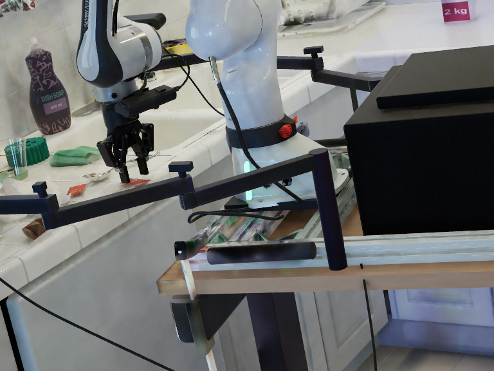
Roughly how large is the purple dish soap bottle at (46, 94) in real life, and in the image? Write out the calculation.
Real span: about 21.4 cm
Endpoints: (36, 50), (56, 133)
Apparent span = sqrt((56 - 36)^2 + (133 - 50)^2) = 85 px
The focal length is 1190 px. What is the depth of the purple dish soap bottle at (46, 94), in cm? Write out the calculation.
Depth = focal length * real span / apparent span = 1190 * 21.4 / 85 = 299.6 cm
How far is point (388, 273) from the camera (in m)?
1.93
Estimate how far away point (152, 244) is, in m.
2.49
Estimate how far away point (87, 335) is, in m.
2.32
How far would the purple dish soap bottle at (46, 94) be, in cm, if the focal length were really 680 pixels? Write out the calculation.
Depth = focal length * real span / apparent span = 680 * 21.4 / 85 = 171.2 cm
